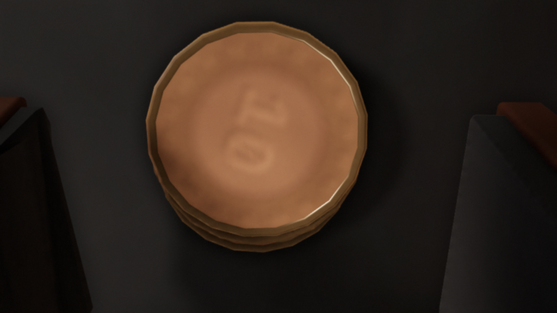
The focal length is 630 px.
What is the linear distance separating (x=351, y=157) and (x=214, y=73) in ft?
0.063

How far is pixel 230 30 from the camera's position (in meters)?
0.071

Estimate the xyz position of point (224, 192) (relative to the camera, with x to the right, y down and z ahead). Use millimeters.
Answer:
(-7, 4, 77)

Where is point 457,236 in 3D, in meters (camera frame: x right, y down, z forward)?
(0.019, 0.008, 0.065)

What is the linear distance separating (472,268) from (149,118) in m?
0.040

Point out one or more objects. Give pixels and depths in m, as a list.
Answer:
- stacked coin [261, 139]: 0.075 m

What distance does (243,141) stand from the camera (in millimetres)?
75

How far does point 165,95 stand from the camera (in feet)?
0.241

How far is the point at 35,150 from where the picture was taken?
2.27 inches

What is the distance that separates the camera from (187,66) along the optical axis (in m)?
0.072

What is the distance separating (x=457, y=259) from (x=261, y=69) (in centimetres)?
3.0

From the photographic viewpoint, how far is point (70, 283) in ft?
0.217

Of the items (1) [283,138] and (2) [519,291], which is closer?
(2) [519,291]

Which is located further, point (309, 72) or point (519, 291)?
point (309, 72)

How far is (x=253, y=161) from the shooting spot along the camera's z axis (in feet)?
0.249

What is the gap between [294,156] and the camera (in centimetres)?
7.6
